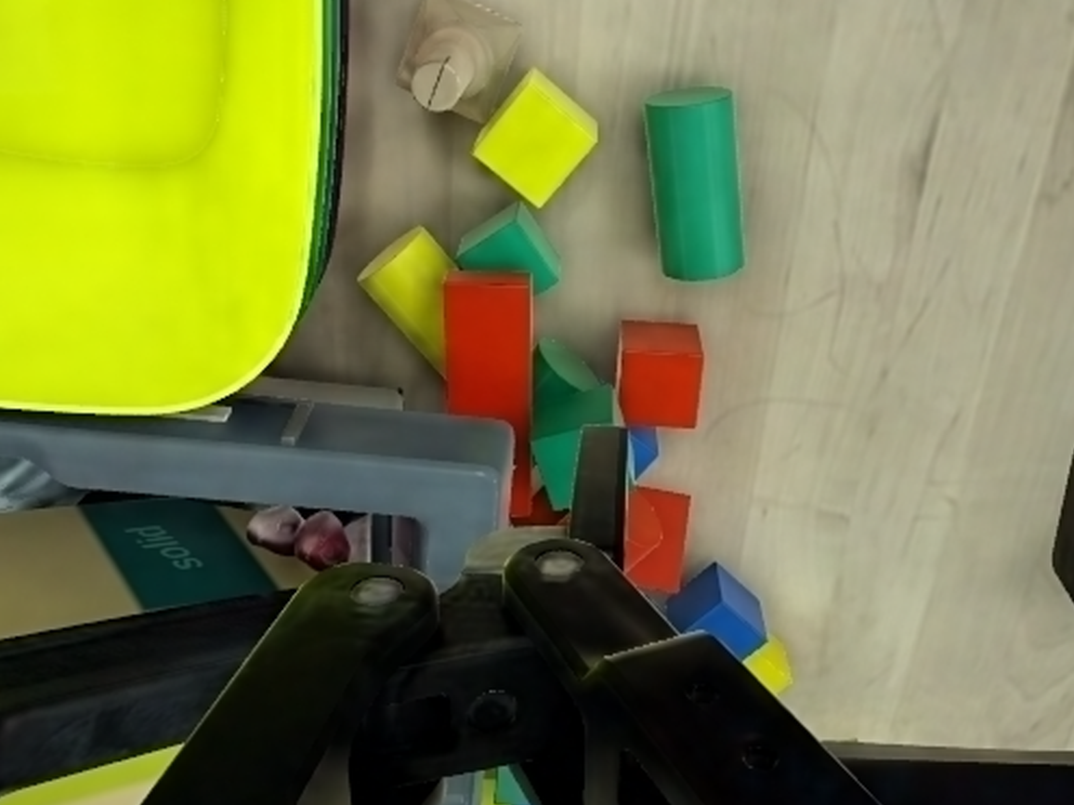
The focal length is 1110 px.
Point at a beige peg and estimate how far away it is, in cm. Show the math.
Position in the image: (470, 76)
Edge pixels: (409, 38), (504, 75)
Size in the image = sqrt((504 - 409)**2 + (75 - 38)**2) = 102 px
Actual size ~ 3.3 cm
Distance = focal length * actual size / size in the image = 1110 * 3.3 / 102 = 35.9 cm
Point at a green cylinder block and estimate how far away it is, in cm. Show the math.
Position in the image: (674, 139)
Edge pixels: (687, 88), (706, 281)
Size in the image = sqrt((706 - 687)**2 + (281 - 88)**2) = 194 px
Actual size ~ 6.4 cm
Distance = focal length * actual size / size in the image = 1110 * 6.4 / 194 = 36.6 cm
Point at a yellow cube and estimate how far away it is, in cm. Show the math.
Position in the image: (551, 128)
Edge pixels: (503, 179), (569, 99)
Size in the image = sqrt((569 - 503)**2 + (179 - 99)**2) = 104 px
Actual size ~ 3.5 cm
Distance = focal length * actual size / size in the image = 1110 * 3.5 / 104 = 37.4 cm
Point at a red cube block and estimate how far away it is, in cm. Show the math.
Position in the image: (642, 390)
Edge pixels: (656, 425), (662, 322)
Size in the image = sqrt((662 - 656)**2 + (425 - 322)**2) = 103 px
Actual size ~ 3.9 cm
Distance = focal length * actual size / size in the image = 1110 * 3.9 / 103 = 42.0 cm
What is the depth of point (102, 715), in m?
0.281
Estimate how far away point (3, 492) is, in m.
0.358
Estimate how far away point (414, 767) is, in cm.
11.6
